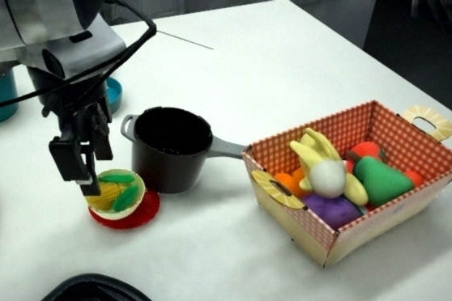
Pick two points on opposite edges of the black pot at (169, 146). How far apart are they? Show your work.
Actual size: about 12.2 cm
Edge pixels: (174, 107), (196, 183)
Size in pixels = sqrt((196 - 174)^2 + (183 - 107)^2) = 79 px
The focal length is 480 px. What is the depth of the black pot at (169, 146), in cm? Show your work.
Depth = focal length * actual size / size in pixels = 480 * 12.2 / 79 = 74.1 cm
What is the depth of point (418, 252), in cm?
66.4
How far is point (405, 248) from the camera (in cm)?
66.7
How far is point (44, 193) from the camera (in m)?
0.697
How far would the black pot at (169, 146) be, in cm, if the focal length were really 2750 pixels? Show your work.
Depth = focal length * actual size / size in pixels = 2750 * 12.2 / 79 = 424.7 cm
